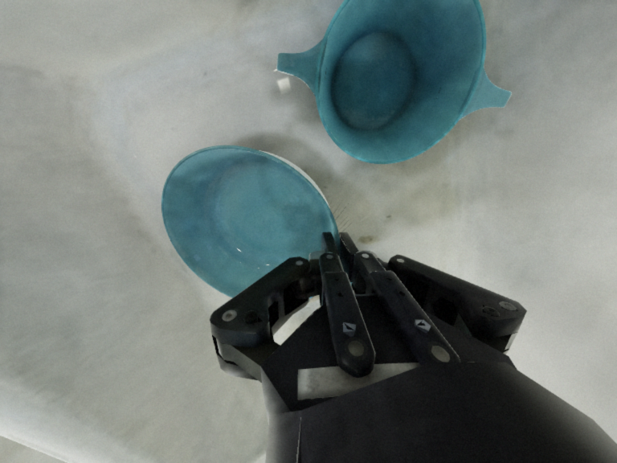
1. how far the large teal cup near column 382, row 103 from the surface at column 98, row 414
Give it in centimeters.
33.8 cm
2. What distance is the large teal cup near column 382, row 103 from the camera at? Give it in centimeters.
18.8 cm
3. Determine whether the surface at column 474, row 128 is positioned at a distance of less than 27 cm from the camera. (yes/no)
yes
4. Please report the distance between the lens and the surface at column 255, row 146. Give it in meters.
0.214 m
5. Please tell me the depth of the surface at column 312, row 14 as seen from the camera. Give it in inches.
6.1 in
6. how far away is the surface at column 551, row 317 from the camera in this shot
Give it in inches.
6.6 in
